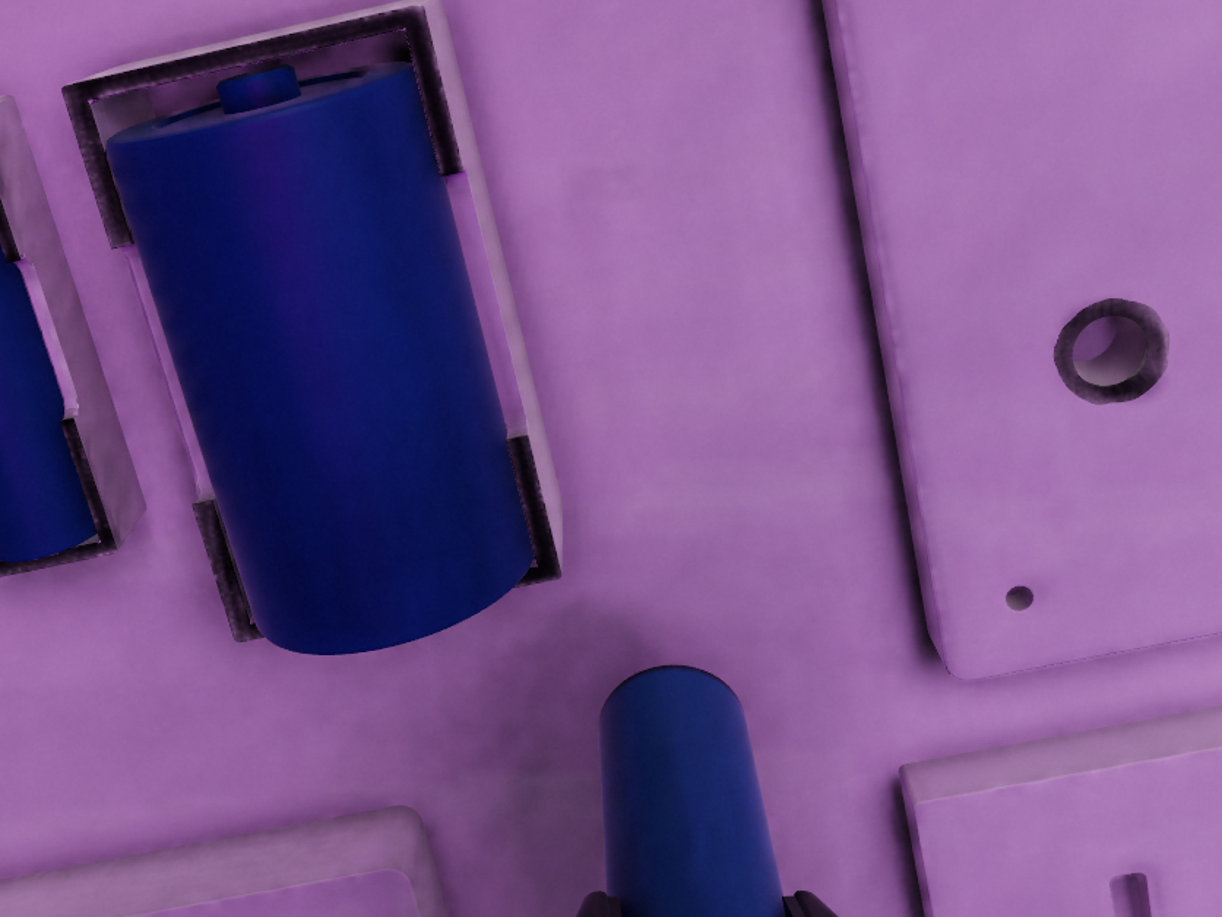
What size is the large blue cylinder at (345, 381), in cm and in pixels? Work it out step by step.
Physical span ≈ 6.2 cm
Endpoints: (248, 72), (425, 637)
Apparent span = √((425 - 248)² + (637 - 72)²) = 592 px
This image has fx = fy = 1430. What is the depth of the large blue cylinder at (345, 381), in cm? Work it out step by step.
Depth = focal length · physical span / apparent span = 1430 · 6.2 / 592 = 15.0 cm
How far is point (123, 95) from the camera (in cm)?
16.1
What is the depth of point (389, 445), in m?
0.147
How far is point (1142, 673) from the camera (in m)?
0.189
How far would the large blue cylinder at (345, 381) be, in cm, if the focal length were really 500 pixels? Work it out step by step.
Depth = focal length · physical span / apparent span = 500 · 6.2 / 592 = 5.2 cm
